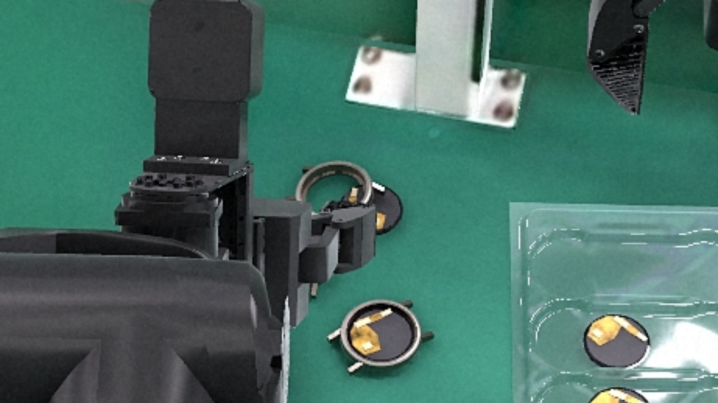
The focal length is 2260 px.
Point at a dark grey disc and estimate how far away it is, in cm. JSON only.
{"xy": [600, 339], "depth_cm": 123.2}
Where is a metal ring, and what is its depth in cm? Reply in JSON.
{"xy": [316, 171], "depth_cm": 129.7}
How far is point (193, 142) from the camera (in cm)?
100.1
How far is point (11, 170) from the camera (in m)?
1.303
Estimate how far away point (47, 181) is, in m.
1.298
